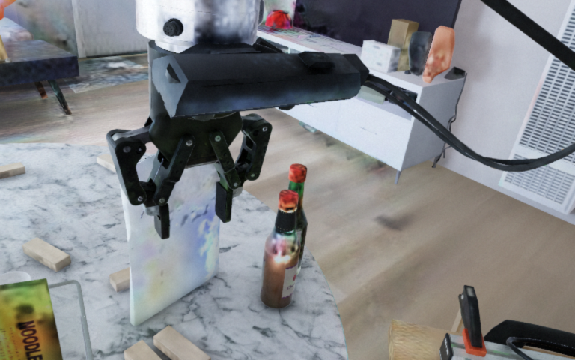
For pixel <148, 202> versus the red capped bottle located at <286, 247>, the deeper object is the red capped bottle located at <286, 247>.
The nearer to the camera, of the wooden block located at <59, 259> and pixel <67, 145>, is the wooden block located at <59, 259>.
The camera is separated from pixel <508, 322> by 26.4 in.
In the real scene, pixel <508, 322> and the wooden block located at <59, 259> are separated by 27.0 in, point to point.
